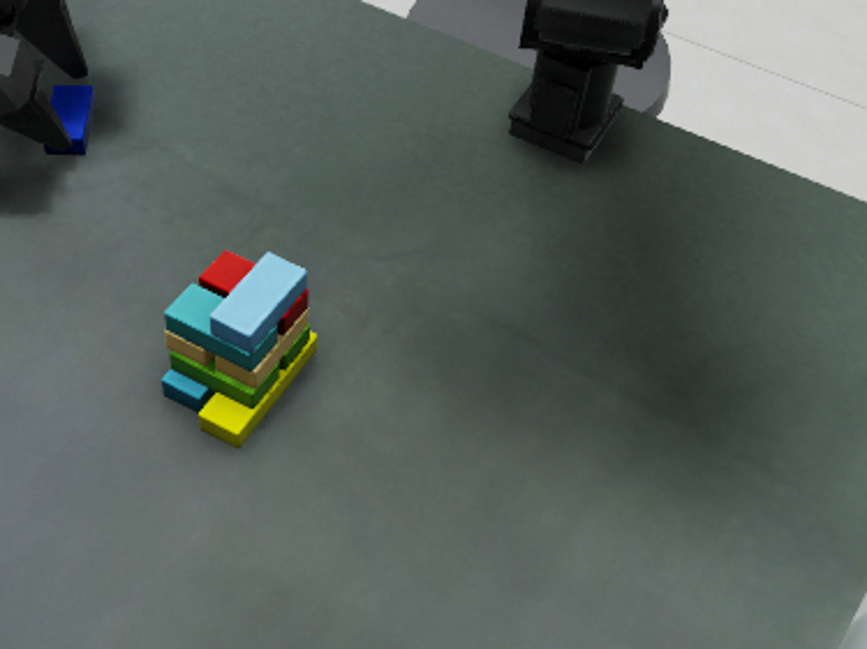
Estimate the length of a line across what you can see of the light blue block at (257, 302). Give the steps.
Actual size ~ 5.7 cm
Edges: (224, 341), (291, 263)
Apparent size = sqrt((291 - 224)**2 + (341 - 263)**2) = 103 px
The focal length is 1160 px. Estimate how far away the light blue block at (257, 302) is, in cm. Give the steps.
Depth = focal length * actual size / apparent size = 1160 * 5.7 / 103 = 64.2 cm
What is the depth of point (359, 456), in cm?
64.8
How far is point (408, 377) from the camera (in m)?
0.686
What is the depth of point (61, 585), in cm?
58.3
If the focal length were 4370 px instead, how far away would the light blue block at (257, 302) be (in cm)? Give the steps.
Depth = focal length * actual size / apparent size = 4370 * 5.7 / 103 = 241.8 cm
